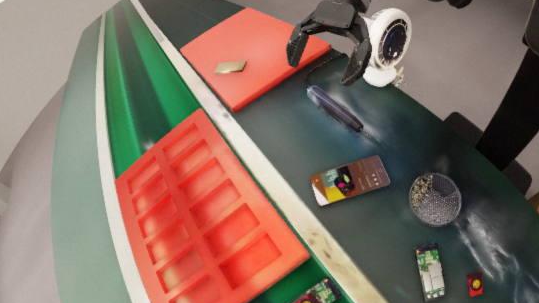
What is the length of the smartphone at its widest or tallest, whichever is longer? Answer in centimeters.
About 16.3 cm
Which object has the greater depth, the flat red box at (240,33) or the red tray at (180,226)?
The flat red box
